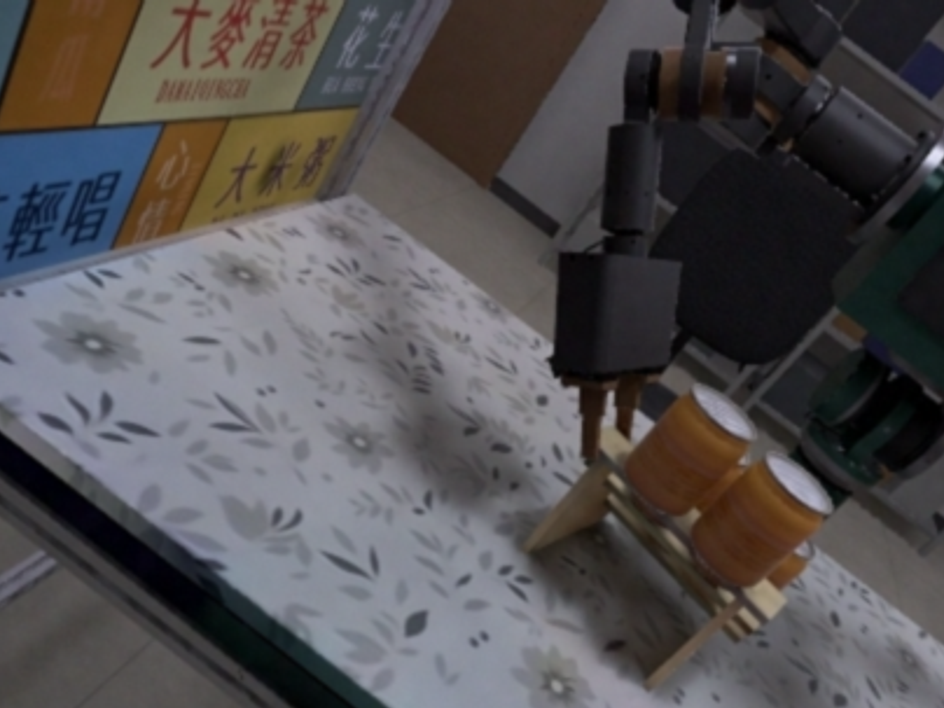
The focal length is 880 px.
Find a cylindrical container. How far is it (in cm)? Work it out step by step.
Pixel: (748, 543)
Opposite edges: (711, 569), (808, 473)
Span in the image = √((808 - 711)² + (569 - 473)²) = 136 px
Real span ≈ 10.5 cm
Depth = focal length × real span / span in the image = 880 × 10.5 / 136 = 67.9 cm
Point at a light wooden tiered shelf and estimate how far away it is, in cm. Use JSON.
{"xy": [599, 496], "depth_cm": 80.0}
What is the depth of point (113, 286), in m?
0.728
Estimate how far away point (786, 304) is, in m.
2.019
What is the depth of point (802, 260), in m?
1.987
